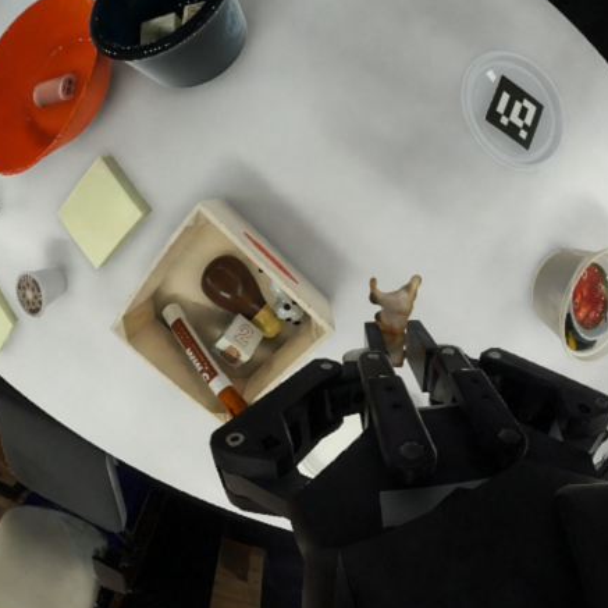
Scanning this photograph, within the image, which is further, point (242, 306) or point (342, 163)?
point (242, 306)

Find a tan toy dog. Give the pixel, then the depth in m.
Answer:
[393,329], 0.154 m

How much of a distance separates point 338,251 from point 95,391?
0.330 metres

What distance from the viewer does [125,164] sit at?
257 millimetres

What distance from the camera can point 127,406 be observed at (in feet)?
1.131

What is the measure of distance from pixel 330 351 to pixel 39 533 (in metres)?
1.264

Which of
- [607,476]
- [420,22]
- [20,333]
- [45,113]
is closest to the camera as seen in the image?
[420,22]

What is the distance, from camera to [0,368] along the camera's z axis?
342 mm

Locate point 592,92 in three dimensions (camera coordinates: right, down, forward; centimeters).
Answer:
(30.1, -23.5, 20.4)

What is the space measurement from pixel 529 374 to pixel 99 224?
0.336 m

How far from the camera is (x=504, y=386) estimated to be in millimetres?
117

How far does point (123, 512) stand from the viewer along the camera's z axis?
0.783m

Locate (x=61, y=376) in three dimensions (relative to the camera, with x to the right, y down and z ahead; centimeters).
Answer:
(-31.1, 8.8, 33.7)

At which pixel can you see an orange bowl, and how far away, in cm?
(31, 128), 23.4 cm

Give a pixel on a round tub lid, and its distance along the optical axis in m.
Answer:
[516,132], 0.228 m

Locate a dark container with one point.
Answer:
(114,36)

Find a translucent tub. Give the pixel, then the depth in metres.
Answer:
[547, 301], 0.248 metres

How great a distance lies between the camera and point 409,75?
0.225 m

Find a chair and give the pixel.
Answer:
(82,557)

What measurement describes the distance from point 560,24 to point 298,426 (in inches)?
17.34

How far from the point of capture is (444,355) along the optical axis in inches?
4.65

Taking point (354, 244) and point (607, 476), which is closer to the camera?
point (354, 244)

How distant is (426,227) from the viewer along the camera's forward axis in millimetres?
269
